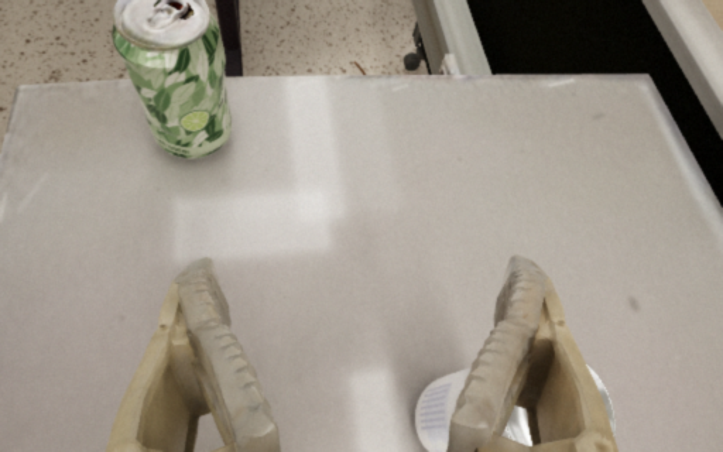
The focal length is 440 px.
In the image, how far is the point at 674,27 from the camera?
548mm

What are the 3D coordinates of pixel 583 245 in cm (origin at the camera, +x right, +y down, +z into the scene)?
(19.0, 1.6, 37.8)

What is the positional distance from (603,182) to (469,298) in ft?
0.604

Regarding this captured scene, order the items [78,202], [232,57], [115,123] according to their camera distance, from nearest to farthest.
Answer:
[78,202]
[115,123]
[232,57]

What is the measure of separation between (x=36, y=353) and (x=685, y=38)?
2.377 feet

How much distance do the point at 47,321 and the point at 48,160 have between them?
0.127 meters

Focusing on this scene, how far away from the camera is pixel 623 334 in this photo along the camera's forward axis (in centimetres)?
34.8

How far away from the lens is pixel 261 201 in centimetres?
35.1

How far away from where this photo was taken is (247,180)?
35.7 cm

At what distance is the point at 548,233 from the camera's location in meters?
0.377

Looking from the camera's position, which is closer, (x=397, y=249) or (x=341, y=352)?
(x=341, y=352)

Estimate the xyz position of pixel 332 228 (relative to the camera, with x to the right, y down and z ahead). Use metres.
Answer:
(-0.023, 0.002, 0.350)

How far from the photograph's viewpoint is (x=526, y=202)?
38.7 centimetres

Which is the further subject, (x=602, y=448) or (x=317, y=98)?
(x=317, y=98)

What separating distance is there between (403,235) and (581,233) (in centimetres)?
15.9

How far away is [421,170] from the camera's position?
38.6 cm

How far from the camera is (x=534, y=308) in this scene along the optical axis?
0.132 metres
